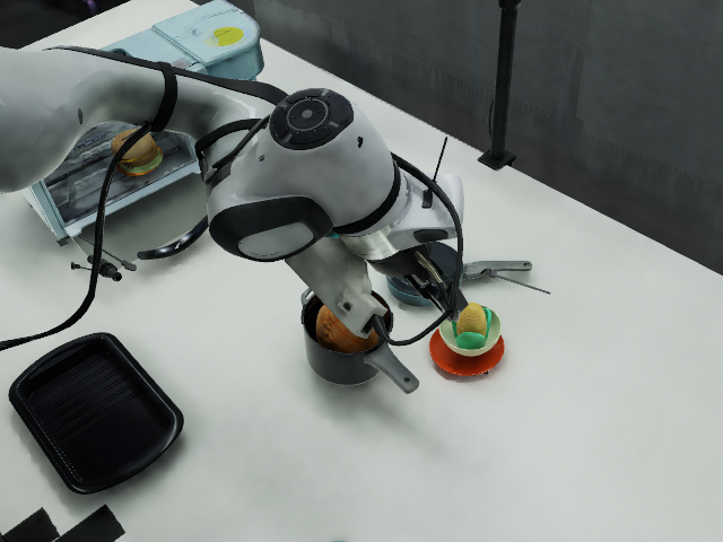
quick check: the small frying pan at (475, 272) or the spot at pixel (311, 494) closer to cam?
the spot at pixel (311, 494)
Give me the difference in range between the spot at pixel (219, 332) and the spot at pixel (51, 519), the first being farther.
roughly 18.2 cm
What's the z-distance of the black baking pan at (92, 448) from the camera?
roughly 99.1 cm
How far is the black saucepan at (355, 367) from where the picture was taken?
roughly 97.5 cm
Quick one: depth of the spot at pixel (408, 131)?
roughly 140.9 cm
Between the spot at pixel (478, 202) and the spot at pixel (146, 512), which is further from where the shot was taken?
the spot at pixel (478, 202)
The spot at pixel (654, 317): less than 60 cm from camera? Reply YES or NO.
NO
